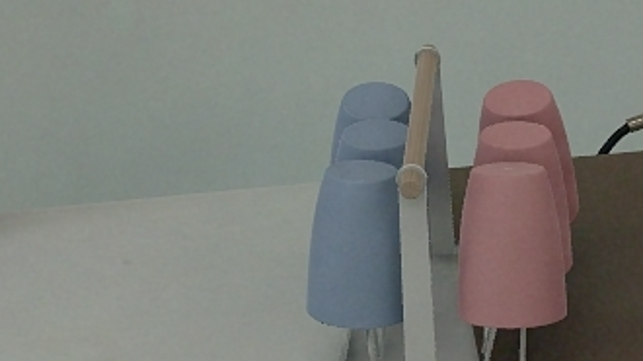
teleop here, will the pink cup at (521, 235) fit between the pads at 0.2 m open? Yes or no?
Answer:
Yes
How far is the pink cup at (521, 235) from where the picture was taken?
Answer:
1.4 m
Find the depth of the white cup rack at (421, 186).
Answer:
1.4 m
